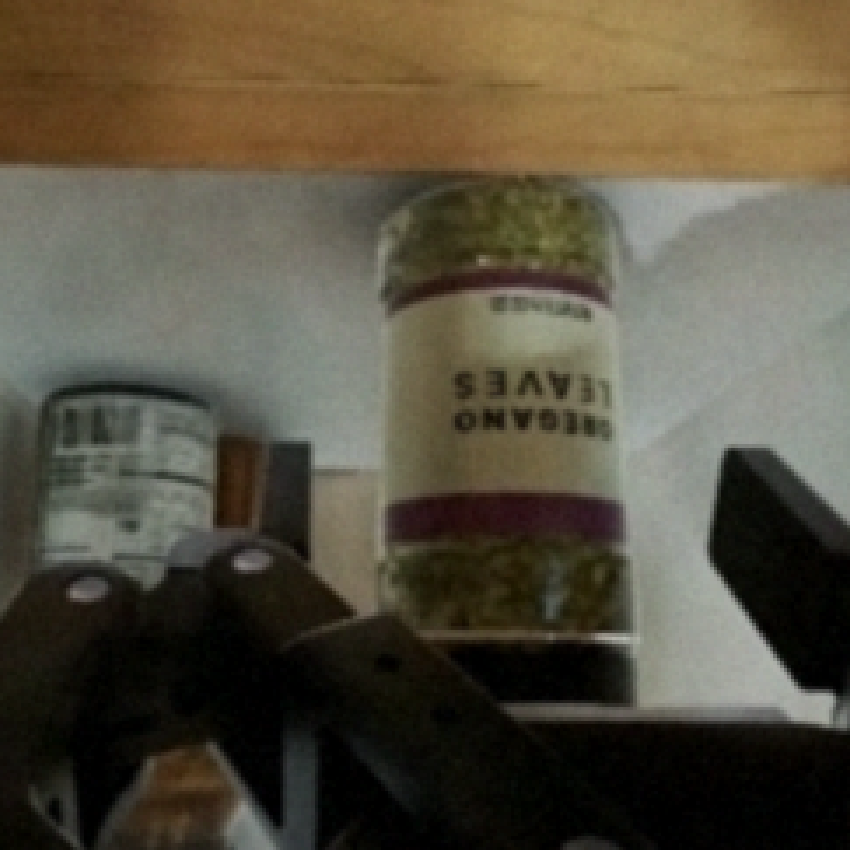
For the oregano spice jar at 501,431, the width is 1.6 in.
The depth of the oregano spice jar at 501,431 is 6.4 in.
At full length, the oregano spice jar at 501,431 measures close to 3.2 in.
